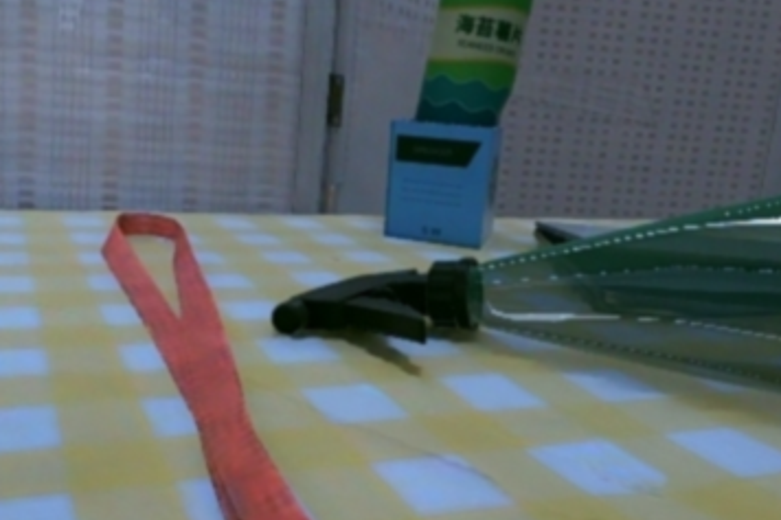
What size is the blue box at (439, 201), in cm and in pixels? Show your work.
True size ≈ 8.2 cm
Opposite edges: (435, 243), (447, 125)
Apparent size = √((447 − 435)² + (243 − 125)²) = 119 px
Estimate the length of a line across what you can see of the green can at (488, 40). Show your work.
True size ≈ 6.3 cm
Opposite edges: (433, 28), (521, 47)
Apparent size = √((521 − 433)² + (47 − 28)²) = 90 px
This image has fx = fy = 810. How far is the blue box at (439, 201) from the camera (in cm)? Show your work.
Depth = focal length × true size / apparent size = 810 × 8.2 / 119 = 55.8 cm
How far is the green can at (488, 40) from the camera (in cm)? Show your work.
Depth = focal length × true size / apparent size = 810 × 6.3 / 90 = 56.7 cm
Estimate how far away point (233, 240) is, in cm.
52.7
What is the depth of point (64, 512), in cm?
18.6
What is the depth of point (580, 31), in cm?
116.3
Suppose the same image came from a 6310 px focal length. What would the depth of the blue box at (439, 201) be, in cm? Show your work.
Depth = focal length × true size / apparent size = 6310 × 8.2 / 119 = 434.8 cm
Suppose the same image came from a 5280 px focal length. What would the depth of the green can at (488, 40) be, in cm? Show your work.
Depth = focal length × true size / apparent size = 5280 × 6.3 / 90 = 369.6 cm
